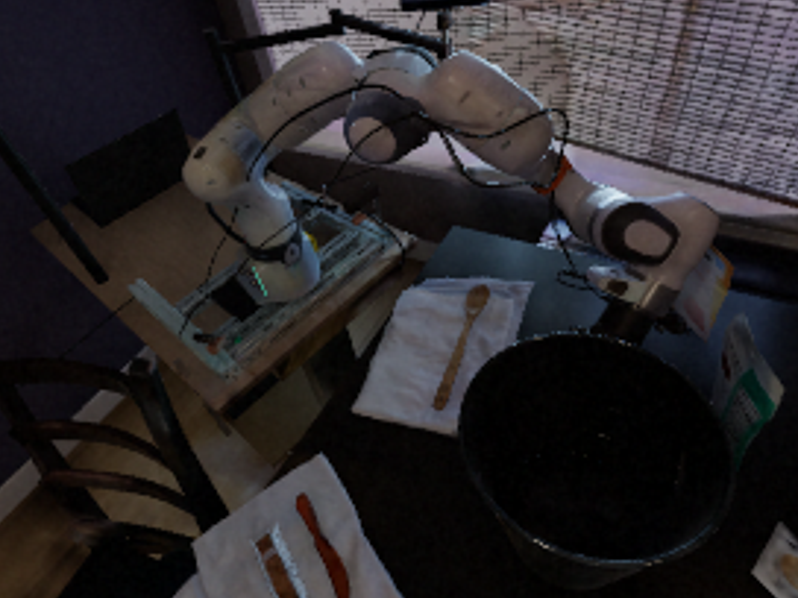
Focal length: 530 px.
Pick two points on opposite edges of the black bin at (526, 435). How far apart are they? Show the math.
Real size ≈ 27.5 cm
Edge pixels: (539, 337), (653, 565)
Size in pixels = √((653 - 539)² + (565 - 337)²) = 255 px
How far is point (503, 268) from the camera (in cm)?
116.0
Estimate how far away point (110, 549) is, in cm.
117.0
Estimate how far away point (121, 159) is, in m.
1.472
